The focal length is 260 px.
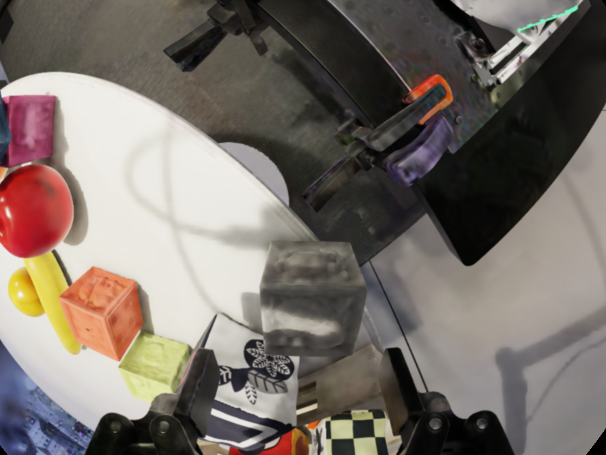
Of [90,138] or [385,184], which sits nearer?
[90,138]

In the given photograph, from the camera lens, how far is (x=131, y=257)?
0.178 metres

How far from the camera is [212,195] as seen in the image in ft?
0.527

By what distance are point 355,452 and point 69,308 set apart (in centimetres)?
30.2

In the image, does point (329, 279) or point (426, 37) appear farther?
point (426, 37)

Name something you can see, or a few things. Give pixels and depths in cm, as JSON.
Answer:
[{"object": "gray cube", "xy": [329, 305], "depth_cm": 13.0}, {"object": "red fruit", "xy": [46, 221], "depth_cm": 12.0}, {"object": "toy cube", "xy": [365, 434], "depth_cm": 21.6}, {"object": "orange cube", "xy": [111, 311], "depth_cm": 14.7}]

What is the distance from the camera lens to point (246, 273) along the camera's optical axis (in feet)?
0.600

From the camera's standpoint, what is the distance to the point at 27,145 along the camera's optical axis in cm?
11.0

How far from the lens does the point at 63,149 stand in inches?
5.59

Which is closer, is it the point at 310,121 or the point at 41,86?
the point at 41,86

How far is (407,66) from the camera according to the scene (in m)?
0.179

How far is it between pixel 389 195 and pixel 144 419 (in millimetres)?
1319

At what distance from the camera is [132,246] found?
0.574 ft

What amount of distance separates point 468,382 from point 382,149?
74.3 cm

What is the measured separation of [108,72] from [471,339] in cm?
203.9

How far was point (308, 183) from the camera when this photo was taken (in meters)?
1.234

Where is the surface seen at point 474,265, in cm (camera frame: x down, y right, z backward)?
(15.0, 65.4, -82.7)

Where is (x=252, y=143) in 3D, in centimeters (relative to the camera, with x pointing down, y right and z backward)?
(-39.7, -23.6, -115.5)
